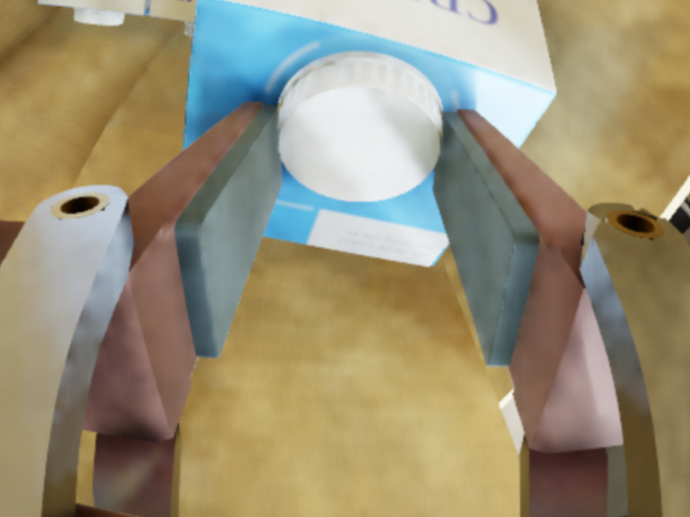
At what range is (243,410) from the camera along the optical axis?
129mm

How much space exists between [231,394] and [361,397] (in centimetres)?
3.6

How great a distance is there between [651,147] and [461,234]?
57mm

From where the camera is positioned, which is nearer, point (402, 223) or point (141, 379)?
point (141, 379)

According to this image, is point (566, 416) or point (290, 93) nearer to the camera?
point (566, 416)

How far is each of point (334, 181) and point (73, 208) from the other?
6.8 centimetres

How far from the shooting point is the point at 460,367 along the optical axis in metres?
0.16

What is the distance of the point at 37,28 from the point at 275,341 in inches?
10.94

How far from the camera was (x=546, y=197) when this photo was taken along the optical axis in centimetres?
6.0

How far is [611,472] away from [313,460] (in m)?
0.18

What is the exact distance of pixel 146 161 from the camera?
0.20 m

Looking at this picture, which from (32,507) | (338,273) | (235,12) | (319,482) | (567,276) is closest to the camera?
(32,507)

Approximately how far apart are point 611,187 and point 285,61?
8.3 cm

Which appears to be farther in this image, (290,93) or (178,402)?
(290,93)

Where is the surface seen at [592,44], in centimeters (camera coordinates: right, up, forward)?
(6.9, 5.9, 12.1)

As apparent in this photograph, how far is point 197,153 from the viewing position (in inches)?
2.80

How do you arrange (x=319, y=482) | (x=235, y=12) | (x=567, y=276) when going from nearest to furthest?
(x=567, y=276) → (x=235, y=12) → (x=319, y=482)

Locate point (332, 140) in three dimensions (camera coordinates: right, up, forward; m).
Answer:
(-0.002, 0.023, 0.097)

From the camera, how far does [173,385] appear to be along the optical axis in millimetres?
54

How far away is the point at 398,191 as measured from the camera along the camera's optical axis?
0.11 m

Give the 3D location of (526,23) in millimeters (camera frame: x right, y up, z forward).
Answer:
(41, 53, 100)

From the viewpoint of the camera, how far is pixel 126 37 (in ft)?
0.97

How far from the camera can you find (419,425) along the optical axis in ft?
0.45
